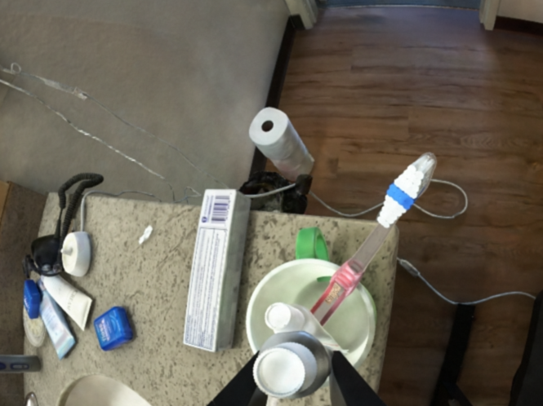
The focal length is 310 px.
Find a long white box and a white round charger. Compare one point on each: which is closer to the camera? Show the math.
Long white box: pixel (221, 282), depth ≈ 24.9 cm
White round charger: pixel (73, 254), depth ≈ 32.2 cm
Depths: 24.9 < 32.2
Closer to the camera: long white box
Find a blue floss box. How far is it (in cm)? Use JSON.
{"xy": [111, 329], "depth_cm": 28.1}
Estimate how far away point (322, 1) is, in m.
1.461
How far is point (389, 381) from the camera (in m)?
0.934
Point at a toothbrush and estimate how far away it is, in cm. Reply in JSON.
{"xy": [349, 278], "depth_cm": 14.9}
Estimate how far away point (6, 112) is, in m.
0.325
